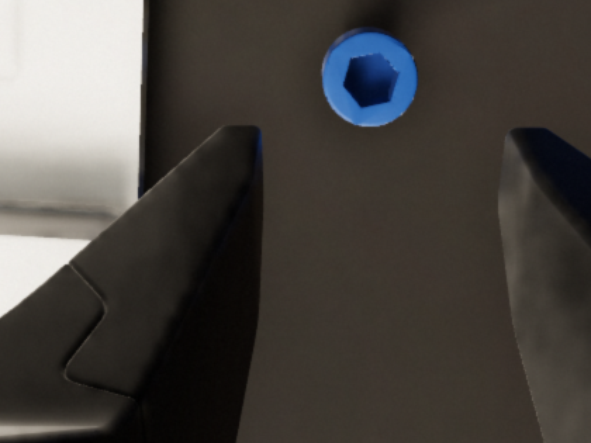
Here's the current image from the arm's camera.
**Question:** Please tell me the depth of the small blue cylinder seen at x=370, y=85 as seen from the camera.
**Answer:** About 14.0 cm.

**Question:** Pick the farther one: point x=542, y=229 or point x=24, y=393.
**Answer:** Point x=542, y=229.

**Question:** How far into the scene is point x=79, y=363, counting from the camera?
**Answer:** About 6.6 cm.

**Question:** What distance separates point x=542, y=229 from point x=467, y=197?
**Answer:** About 7.6 cm.

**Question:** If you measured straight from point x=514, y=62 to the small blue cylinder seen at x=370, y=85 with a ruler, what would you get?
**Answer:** About 3.4 cm.

